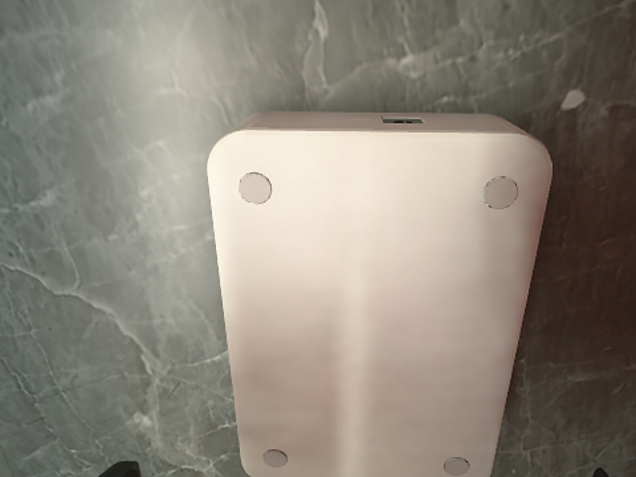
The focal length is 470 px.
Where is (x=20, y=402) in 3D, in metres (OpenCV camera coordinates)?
(-0.099, 0.054, 0.159)

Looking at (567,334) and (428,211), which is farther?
(567,334)

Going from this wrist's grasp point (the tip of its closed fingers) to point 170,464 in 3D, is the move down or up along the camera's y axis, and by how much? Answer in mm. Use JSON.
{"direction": "down", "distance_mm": 26}

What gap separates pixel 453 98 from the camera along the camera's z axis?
107 millimetres

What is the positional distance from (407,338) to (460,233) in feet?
0.09

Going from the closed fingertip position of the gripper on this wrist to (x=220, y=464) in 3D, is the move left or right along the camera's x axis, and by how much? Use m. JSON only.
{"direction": "left", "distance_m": 0.043}

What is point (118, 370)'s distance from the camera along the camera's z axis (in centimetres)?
15.0

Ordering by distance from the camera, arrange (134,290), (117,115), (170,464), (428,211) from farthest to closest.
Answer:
(170,464), (134,290), (117,115), (428,211)

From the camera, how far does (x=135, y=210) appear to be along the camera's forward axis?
0.13 metres

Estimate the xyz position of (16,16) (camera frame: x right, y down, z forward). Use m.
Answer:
(-0.068, -0.050, 0.108)

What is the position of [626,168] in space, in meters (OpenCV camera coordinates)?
(0.075, -0.017, 0.110)

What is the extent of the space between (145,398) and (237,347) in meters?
0.06

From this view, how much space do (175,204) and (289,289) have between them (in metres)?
0.04

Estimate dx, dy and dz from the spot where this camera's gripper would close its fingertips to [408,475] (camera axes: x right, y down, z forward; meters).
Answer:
(0.016, 0.012, 0.032)

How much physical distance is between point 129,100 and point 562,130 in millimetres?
103

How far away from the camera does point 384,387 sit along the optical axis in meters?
0.12

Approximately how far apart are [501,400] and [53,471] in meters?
0.16

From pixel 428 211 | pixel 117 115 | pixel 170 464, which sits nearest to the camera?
pixel 428 211

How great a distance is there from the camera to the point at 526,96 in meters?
0.10

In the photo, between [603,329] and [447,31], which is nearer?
[447,31]

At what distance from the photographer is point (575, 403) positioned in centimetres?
14.1

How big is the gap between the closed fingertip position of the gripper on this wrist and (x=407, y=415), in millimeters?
28

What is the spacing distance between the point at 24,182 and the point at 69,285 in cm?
3.1

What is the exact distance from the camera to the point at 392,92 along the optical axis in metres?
0.11

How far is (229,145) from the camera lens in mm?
93

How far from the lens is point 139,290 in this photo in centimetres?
13.6

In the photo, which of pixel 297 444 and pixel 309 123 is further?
pixel 297 444
